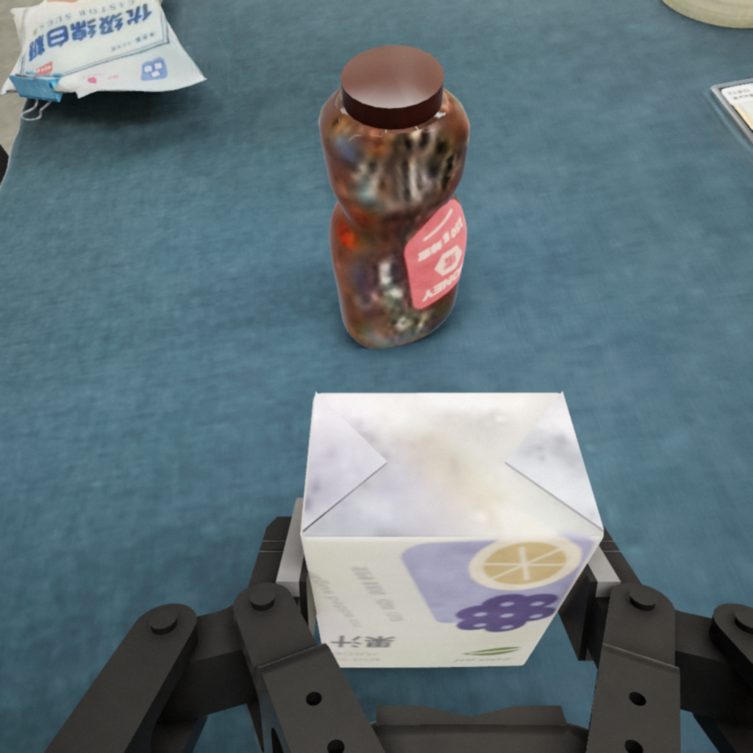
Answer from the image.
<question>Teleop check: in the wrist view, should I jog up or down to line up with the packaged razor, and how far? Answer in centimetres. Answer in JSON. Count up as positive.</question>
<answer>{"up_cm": 14.2}</answer>
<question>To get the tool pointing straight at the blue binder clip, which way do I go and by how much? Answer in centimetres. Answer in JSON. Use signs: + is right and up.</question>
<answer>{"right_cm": -25.4, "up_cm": 15.2}</answer>
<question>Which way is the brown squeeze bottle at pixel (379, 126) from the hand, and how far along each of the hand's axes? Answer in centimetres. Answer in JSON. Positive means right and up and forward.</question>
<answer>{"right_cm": -1.5, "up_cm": 11.0, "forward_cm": 8.1}</answer>
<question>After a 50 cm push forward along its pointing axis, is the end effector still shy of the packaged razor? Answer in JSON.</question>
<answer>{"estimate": false}</answer>
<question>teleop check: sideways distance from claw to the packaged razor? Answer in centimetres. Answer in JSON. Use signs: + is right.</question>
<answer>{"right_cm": 23.5}</answer>
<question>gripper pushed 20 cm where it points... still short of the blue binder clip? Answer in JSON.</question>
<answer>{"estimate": true}</answer>
